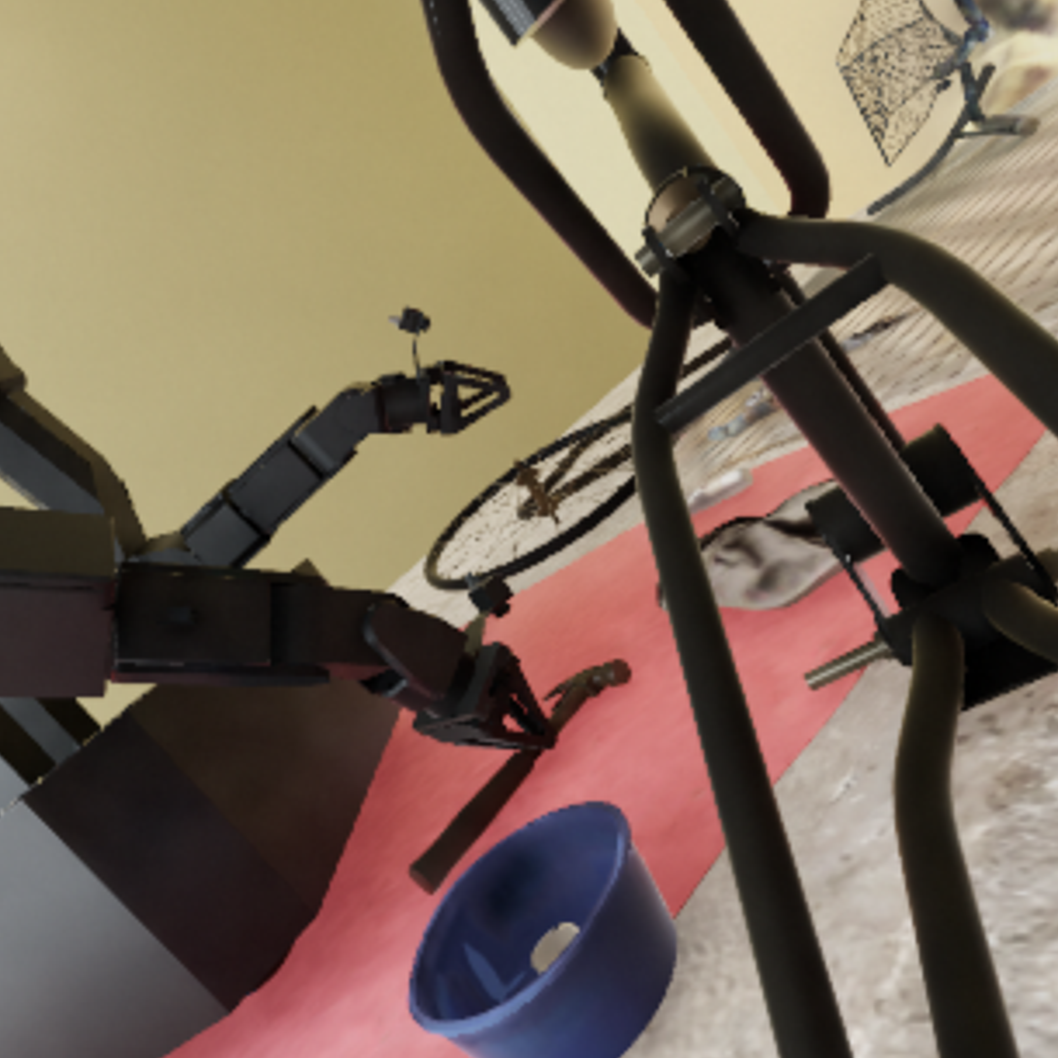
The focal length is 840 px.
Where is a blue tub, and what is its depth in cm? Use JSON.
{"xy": [522, 875], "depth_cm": 48.2}
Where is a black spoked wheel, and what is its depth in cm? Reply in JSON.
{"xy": [463, 518], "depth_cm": 177.5}
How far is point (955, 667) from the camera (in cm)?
37.9
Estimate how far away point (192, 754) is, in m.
0.63
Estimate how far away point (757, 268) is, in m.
0.34
